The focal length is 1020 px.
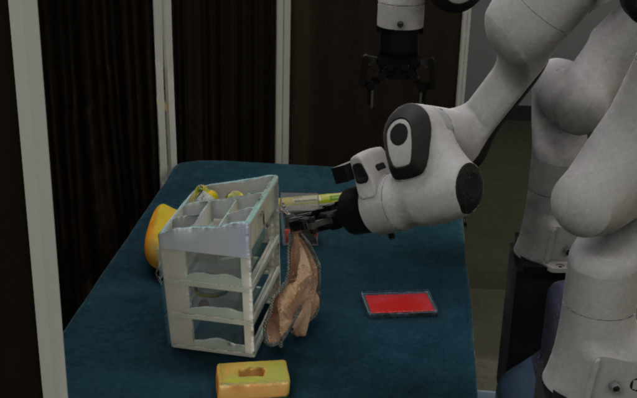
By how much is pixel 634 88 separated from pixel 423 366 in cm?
57.2

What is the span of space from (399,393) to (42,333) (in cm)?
62.9

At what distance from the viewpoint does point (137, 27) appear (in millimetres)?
2400

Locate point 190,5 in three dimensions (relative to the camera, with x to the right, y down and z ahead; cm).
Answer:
(-31.7, -47.7, 251.3)

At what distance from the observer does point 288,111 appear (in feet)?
9.65

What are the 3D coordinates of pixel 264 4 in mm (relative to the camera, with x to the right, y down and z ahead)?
(-148, -530, 2774)

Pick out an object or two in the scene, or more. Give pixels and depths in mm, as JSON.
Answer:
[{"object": "organizer", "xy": [197, 291], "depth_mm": 1664}, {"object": "towel", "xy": [295, 291], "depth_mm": 1648}]

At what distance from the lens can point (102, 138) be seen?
2.42m

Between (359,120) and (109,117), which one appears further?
(359,120)

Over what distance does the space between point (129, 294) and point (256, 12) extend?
1122 mm

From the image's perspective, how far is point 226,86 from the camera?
2711 millimetres

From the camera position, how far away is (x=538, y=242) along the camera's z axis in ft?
6.59

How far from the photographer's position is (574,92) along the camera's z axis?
1.83 metres

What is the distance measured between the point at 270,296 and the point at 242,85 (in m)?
1.04

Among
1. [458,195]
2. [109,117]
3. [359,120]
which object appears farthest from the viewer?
[359,120]

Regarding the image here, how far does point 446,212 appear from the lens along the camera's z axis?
1428 millimetres

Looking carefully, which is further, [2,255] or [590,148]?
[590,148]

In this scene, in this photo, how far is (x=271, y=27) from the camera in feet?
9.29
